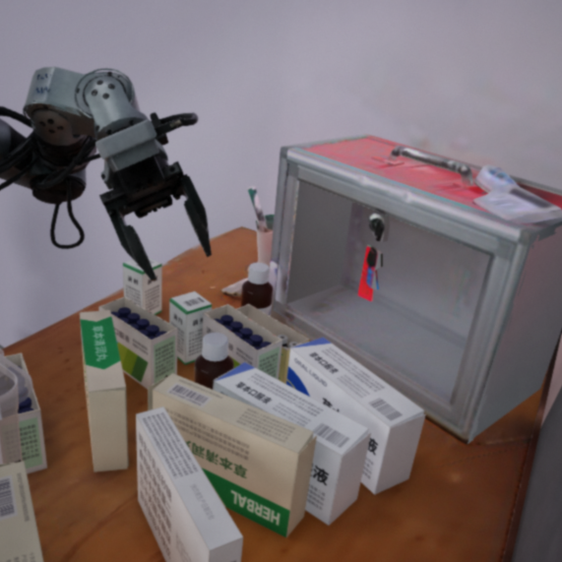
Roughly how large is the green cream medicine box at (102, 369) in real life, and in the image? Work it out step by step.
Physical span ≈ 17.3 cm
Endpoints: (97, 311), (113, 470)
Span in the image = √((113 - 97)² + (470 - 311)²) = 160 px
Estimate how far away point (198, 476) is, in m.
0.443
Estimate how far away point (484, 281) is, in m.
0.580
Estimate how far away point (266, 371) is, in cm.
68.0
